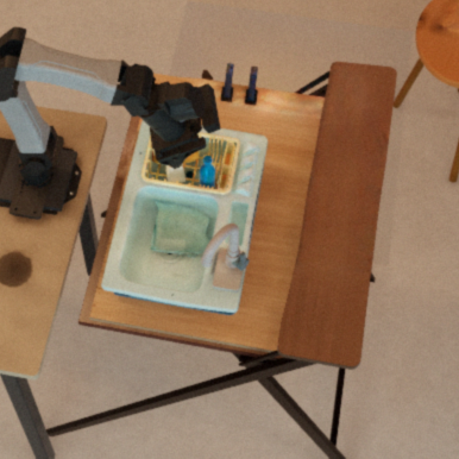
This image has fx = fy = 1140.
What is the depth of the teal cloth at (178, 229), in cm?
228.0
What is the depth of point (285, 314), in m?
2.079
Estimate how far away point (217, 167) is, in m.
2.275
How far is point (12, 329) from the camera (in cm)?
221.9
